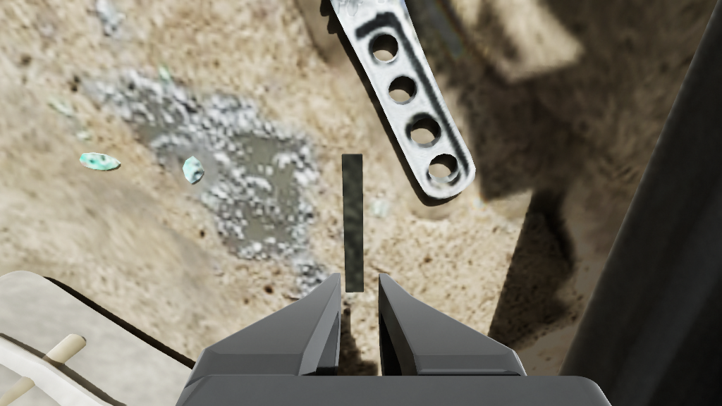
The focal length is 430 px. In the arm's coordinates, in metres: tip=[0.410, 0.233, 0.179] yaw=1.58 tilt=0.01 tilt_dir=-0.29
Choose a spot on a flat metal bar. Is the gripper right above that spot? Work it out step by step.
Flat metal bar: at (376, 23)
Spot straight below the gripper: (360, 198)
Error right in the image ~ 0.007 m
Error up in the image ~ 0.086 m
Image right, in the arm's axes = (cos(yaw), sin(yaw)) = (cos(1.58), sin(1.58)) = (-0.009, 1.000)
Image up, in the arm's axes = (-sin(yaw), cos(yaw)) = (-1.000, -0.009)
Move = error right * image right + error up * image up = 0.007 * (-0.009, 1.000) + 0.086 * (-1.000, -0.009) = (-0.086, 0.006) m
Target = tip + move = (0.410, 0.233) + (-0.086, 0.006) = (0.324, 0.239) m
Distance to move = sqrt((-0.086)**2 + 0.006**2) = 0.086 m
Lined up (within 0.02 m)? 0.086 >= 0.02, so no
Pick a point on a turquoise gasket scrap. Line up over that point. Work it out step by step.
Turquoise gasket scrap: at (96, 161)
Spot straight below the gripper: (360, 198)
Error right in the image ~ -0.136 m
Error up in the image ~ 0.019 m
Image right, in the arm's axes = (cos(yaw), sin(yaw)) = (cos(1.58), sin(1.58)) = (-0.009, 1.000)
Image up, in the arm's axes = (-sin(yaw), cos(yaw)) = (-1.000, -0.009)
Move = error right * image right + error up * image up = -0.136 * (-0.009, 1.000) + 0.019 * (-1.000, -0.009) = (-0.018, -0.136) m
Target = tip + move = (0.410, 0.233) + (-0.018, -0.136) = (0.392, 0.097) m
Distance to move = sqrt((-0.018)**2 + (-0.136)**2) = 0.137 m
Lined up before the move (within 0.02 m)? 0.137 >= 0.02, so no
